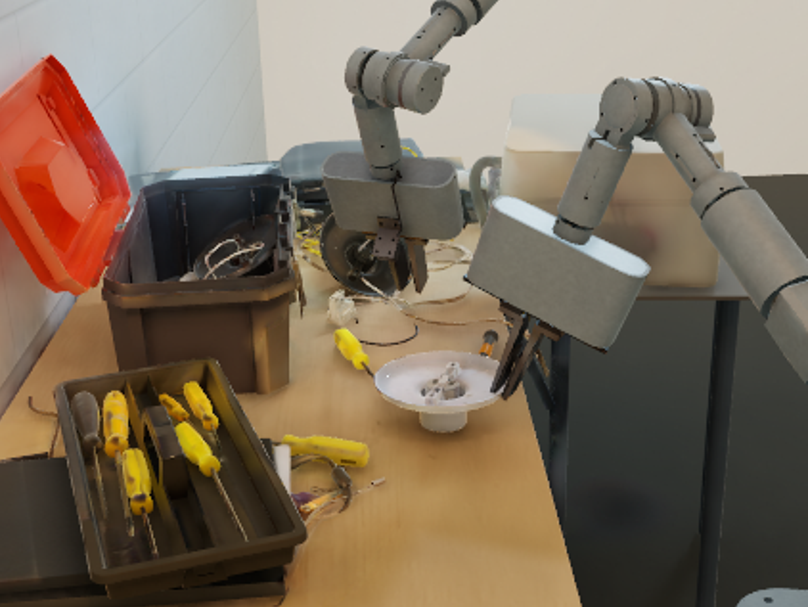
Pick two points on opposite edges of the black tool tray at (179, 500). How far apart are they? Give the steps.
Physical span ≈ 17.2 cm
Edges: (74, 494), (267, 455)
Span in the image = sqrt((267 - 74)^2 + (494 - 455)^2) = 197 px
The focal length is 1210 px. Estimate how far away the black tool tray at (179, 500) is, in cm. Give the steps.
Depth = focal length * physical span / span in the image = 1210 * 17.2 / 197 = 105.6 cm
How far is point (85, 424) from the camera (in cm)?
119.3
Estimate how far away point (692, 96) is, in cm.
107.6
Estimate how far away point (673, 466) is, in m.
2.654
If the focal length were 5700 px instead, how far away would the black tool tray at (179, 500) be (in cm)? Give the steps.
Depth = focal length * physical span / span in the image = 5700 * 17.2 / 197 = 497.7 cm
